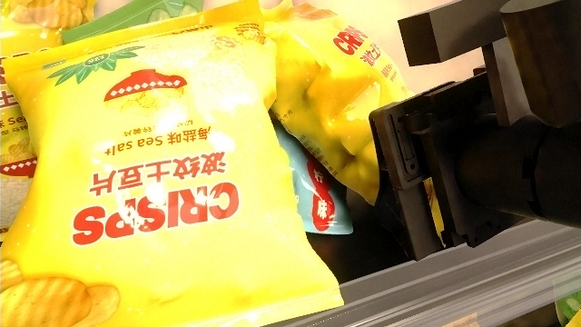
- Roughly how far is the point at (242, 210) from the point at (485, 48) in the actual scene? Use centimeters. Answer in JSON.
- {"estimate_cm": 15.6}
- Camera-to-point at (485, 48) range? Use centimeters. Answer in JSON.
- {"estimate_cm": 26.5}
- the depth at the point at (305, 277)? Use centimeters. Answer in JSON.
- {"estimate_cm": 30.5}
- So how much further back is the point at (310, 107) than the point at (242, 210), then? Use centimeters. Answer in JSON.
- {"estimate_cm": 9.3}
- the point at (243, 302) further than 46 cm from cam
Answer in JSON.
- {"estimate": false}
- please estimate depth for the point at (180, 189)
Use centimeters. Answer in JSON.
- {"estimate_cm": 26.9}
